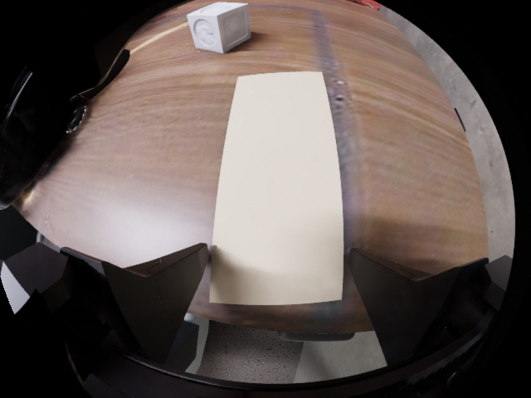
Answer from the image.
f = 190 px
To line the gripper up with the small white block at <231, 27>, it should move 0.05 m left and 0.21 m up.
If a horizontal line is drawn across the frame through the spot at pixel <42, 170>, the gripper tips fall below it.
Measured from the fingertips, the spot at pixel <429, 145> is 0.18 m away.
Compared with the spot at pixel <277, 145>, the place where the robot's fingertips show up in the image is lower.
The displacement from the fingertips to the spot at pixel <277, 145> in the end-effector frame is 0.00 m left, 0.06 m up and 0.04 m forward.
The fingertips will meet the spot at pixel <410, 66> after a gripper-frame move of 0.22 m right, 0.22 m up and 0.13 m forward.
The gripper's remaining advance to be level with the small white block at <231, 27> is 0.09 m.
